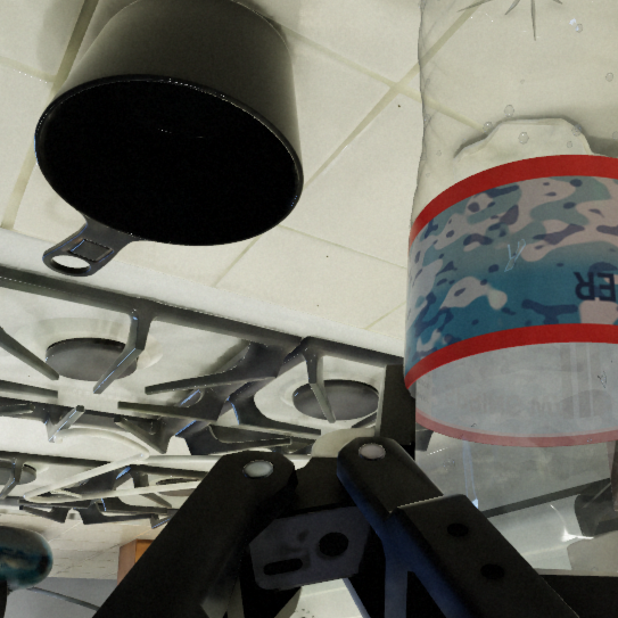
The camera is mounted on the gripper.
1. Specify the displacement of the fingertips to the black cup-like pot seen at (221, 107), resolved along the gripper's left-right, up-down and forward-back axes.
Left 10.7 cm, up 5.3 cm and forward 15.6 cm.
